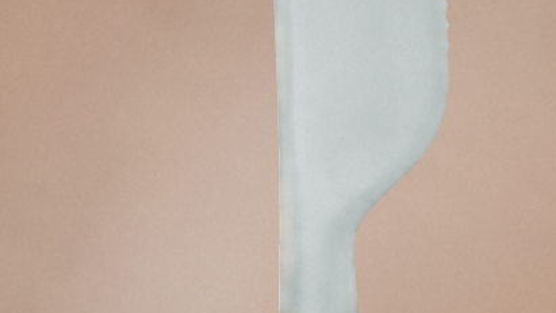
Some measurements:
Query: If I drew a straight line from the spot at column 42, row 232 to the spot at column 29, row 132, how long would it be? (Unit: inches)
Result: 1.9
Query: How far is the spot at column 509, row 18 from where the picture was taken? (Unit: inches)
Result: 12.5
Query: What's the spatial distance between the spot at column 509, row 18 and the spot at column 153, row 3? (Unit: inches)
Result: 5.8
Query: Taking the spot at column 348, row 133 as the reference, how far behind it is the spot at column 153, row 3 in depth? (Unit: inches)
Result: 8.6
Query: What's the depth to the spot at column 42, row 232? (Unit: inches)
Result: 14.3
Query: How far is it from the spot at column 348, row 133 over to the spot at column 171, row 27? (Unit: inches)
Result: 9.2
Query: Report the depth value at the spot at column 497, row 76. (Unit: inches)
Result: 12.8
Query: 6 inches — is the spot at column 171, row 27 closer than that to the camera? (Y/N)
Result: N.
